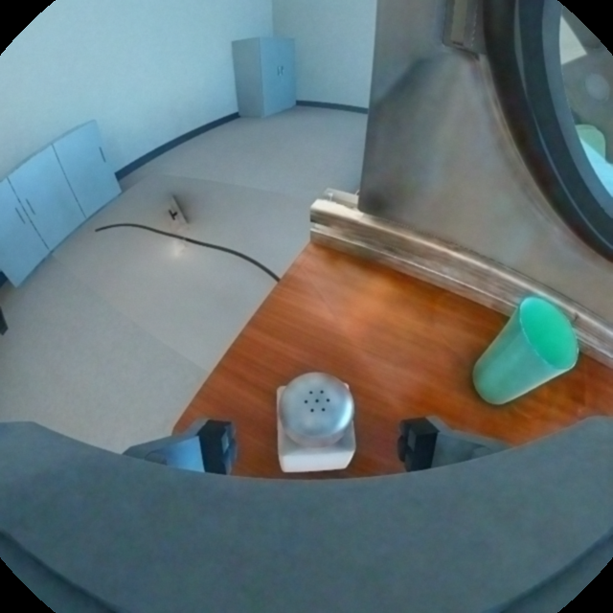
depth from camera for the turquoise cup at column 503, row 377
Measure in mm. 128 millimeters
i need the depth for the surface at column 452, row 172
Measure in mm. 146 millimeters
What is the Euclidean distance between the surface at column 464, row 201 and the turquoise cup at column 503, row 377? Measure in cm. 11.8 centimeters
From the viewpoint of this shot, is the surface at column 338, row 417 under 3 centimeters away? Nope
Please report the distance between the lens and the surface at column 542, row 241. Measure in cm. 14.0 centimeters
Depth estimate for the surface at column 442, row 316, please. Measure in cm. 19.5 centimeters
